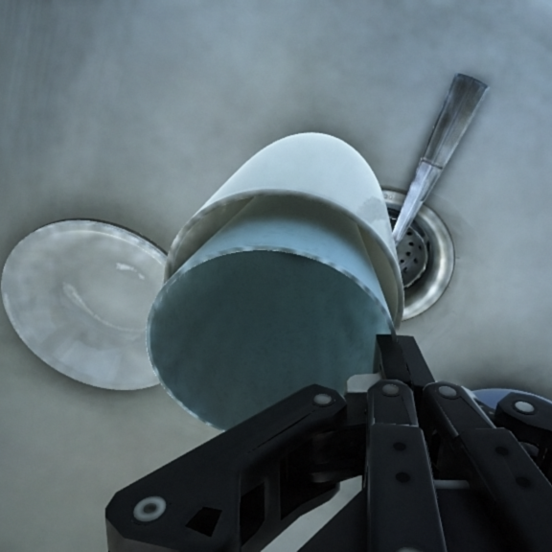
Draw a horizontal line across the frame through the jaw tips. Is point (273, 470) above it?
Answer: No.
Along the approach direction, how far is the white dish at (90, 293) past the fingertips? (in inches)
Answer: 7.6 inches.
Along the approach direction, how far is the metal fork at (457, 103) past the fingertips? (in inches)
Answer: 5.6 inches.
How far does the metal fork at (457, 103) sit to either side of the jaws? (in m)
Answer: Right by 0.057 metres.
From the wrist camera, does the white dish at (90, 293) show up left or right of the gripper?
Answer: Left.
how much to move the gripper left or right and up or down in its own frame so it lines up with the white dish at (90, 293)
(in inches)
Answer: Left by 8.0 inches, then down by 1.4 inches.
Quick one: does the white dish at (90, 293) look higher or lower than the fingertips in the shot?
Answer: Higher.
